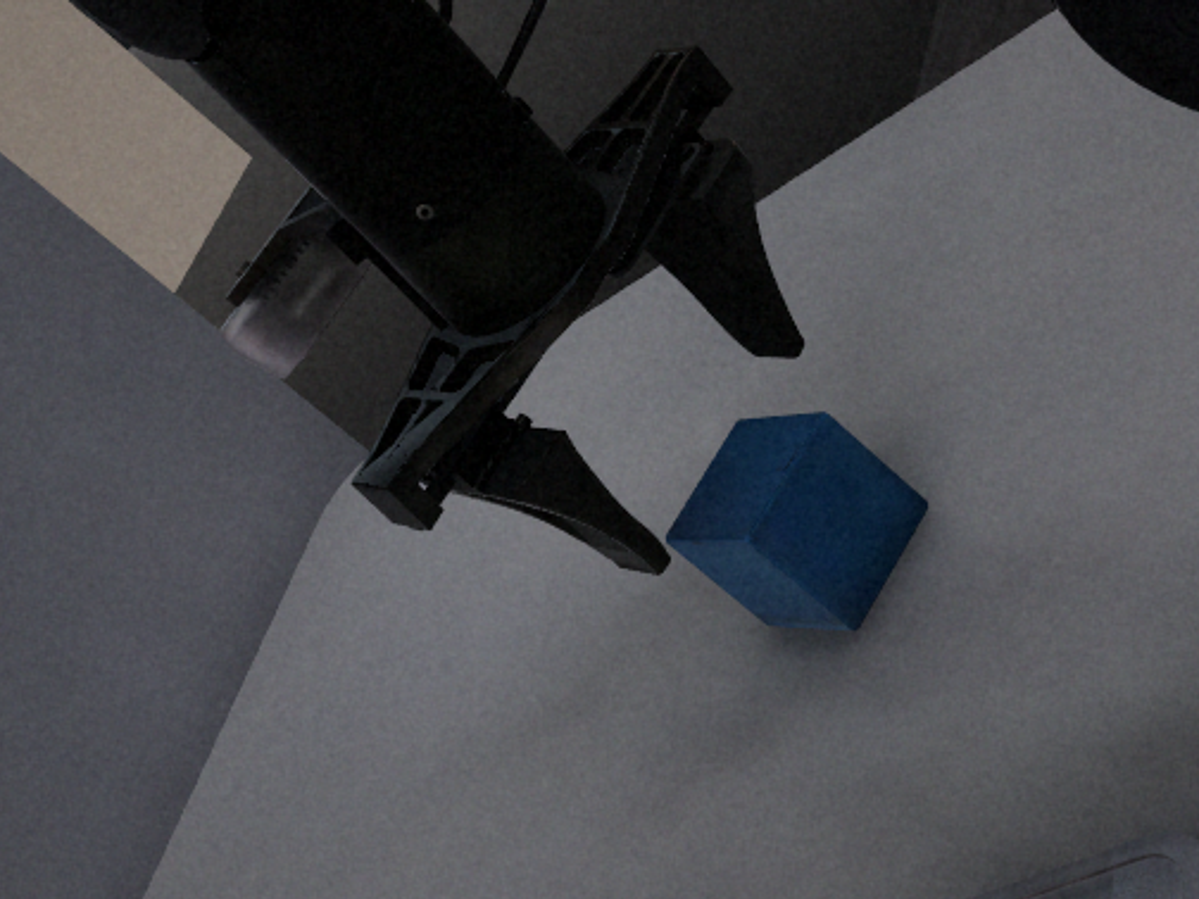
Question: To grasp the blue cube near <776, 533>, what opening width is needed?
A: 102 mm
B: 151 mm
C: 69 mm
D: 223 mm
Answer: C

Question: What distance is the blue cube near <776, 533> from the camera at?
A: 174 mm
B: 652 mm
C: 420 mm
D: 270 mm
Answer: B

